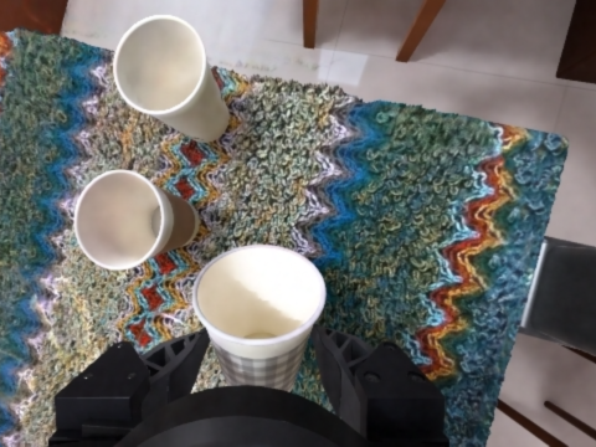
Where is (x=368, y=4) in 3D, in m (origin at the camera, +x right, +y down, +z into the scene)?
(0.251, -0.838, 0.964)

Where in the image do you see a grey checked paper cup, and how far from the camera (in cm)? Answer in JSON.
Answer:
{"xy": [275, 324], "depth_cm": 19.4}

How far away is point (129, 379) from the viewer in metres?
0.08

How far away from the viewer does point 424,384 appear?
8.8cm

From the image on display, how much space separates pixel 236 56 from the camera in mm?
962

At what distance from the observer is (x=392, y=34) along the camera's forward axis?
0.96m

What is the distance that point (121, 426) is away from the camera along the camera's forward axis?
0.07m

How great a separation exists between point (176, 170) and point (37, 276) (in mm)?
215

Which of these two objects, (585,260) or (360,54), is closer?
(585,260)

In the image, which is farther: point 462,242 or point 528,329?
point 528,329

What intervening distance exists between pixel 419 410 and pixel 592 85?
138.1 centimetres

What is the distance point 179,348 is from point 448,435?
0.863ft

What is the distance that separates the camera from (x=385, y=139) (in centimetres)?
24.8

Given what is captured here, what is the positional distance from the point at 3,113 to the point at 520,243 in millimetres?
584

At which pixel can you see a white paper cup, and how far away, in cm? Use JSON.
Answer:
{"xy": [170, 51], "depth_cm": 19.3}

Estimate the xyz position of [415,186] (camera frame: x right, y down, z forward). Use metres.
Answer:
(0.108, -0.035, 0.248)

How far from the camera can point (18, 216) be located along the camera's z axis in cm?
24.9

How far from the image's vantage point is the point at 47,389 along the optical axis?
0.796 ft

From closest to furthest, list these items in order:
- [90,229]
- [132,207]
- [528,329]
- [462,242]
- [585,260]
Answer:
[90,229], [132,207], [462,242], [585,260], [528,329]
